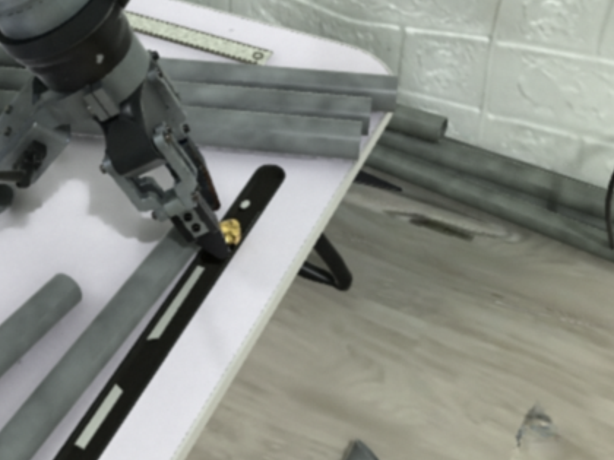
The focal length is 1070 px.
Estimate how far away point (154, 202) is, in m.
0.591
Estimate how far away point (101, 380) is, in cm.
59.9
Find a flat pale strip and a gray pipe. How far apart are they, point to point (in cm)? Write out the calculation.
Flat pale strip: at (182, 35), depth ~ 84.7 cm
Gray pipe: at (12, 438), depth ~ 54.5 cm
Gap in the image plane ~ 25.8 cm
Depth gap = 84.7 - 54.5 = 30.2 cm
Straight-line distance = sqrt(gap in the image plane**2 + depth gap**2) = sqrt(25.8**2 + 30.2**2) = 39.7 cm
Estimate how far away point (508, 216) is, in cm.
101.5
